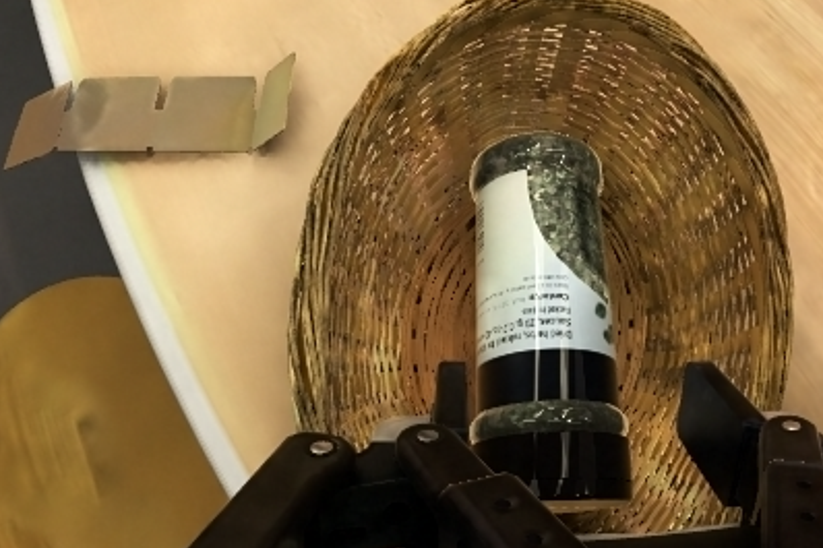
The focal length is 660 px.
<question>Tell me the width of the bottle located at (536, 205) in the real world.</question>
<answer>roughly 0.04 m</answer>
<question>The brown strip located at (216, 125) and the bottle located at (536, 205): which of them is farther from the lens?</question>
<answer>Probably the brown strip.</answer>
